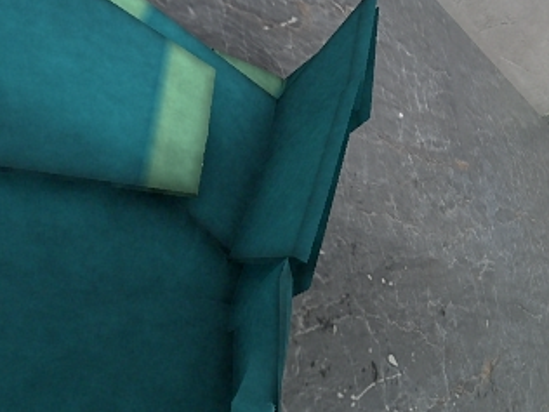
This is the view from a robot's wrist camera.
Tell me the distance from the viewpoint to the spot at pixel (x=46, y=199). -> 144mm
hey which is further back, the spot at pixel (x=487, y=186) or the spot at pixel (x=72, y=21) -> the spot at pixel (x=487, y=186)
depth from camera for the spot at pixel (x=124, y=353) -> 146mm
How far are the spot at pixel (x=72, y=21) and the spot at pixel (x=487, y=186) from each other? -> 368mm
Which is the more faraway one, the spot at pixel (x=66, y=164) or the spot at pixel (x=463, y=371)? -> the spot at pixel (x=463, y=371)
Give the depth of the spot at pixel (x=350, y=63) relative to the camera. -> 166mm
